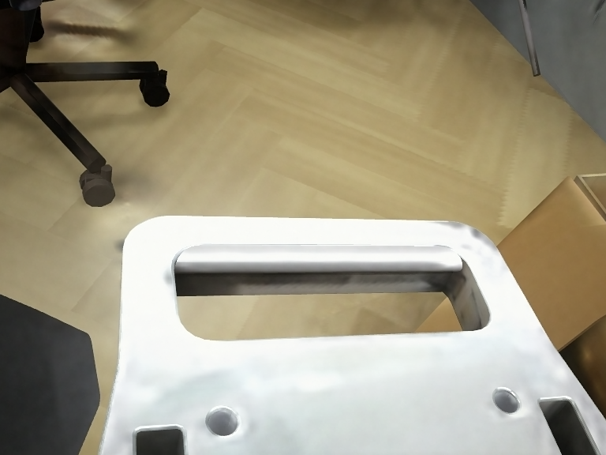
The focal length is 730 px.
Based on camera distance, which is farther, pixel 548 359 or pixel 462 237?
pixel 462 237

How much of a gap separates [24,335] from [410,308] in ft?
3.957

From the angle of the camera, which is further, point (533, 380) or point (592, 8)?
point (592, 8)

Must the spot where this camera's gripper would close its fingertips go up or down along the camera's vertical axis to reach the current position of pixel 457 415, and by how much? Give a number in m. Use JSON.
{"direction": "down", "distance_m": 0.032}

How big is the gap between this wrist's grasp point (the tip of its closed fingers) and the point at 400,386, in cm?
10.4

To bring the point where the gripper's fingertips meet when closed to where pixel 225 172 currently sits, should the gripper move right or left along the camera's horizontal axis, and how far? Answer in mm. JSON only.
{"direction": "left", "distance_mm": 157}

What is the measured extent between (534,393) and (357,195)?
1.239 metres

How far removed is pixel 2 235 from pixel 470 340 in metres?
1.095

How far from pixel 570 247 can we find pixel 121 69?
1.001 m

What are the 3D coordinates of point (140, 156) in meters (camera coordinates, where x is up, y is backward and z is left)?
(0.135, -1.383, 0.306)

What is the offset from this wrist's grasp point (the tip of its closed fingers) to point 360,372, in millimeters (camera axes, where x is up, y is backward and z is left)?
(-21, -100, -8)

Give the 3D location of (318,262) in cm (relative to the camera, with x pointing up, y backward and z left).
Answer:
(-1.1, -23.0, -0.5)

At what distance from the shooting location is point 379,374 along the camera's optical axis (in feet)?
0.662

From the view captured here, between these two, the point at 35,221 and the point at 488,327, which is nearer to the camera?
the point at 488,327

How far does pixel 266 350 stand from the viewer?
199 mm

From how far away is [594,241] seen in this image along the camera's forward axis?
2.176 ft

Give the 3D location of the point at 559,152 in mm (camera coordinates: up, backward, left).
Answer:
(180, -1721, -613)

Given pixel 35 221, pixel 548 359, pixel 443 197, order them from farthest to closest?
pixel 443 197 → pixel 35 221 → pixel 548 359

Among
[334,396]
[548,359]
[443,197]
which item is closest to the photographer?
[334,396]

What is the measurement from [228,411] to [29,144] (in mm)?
1265

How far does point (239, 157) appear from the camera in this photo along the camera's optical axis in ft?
4.736

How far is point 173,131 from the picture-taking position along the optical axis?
145.5 cm

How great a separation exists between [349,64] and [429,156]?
0.354 metres

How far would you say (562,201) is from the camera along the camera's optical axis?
0.707 m

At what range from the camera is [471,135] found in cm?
168.6

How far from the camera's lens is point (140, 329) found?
0.195 m

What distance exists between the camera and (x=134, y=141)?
4.618 ft
